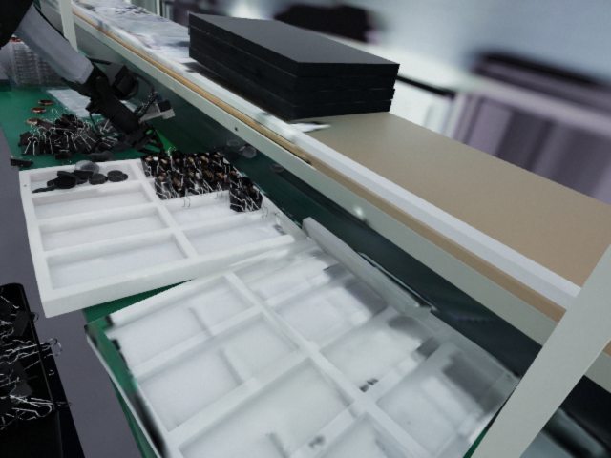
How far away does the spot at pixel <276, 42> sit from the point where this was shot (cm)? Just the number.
86.2

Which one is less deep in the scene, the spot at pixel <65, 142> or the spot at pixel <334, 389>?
spot at pixel <334, 389>

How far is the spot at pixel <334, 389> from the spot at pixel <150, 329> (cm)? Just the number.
28.0

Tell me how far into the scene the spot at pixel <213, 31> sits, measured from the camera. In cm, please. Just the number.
94.4

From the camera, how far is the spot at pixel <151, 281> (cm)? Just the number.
66.6

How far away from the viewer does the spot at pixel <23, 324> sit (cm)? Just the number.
66.4

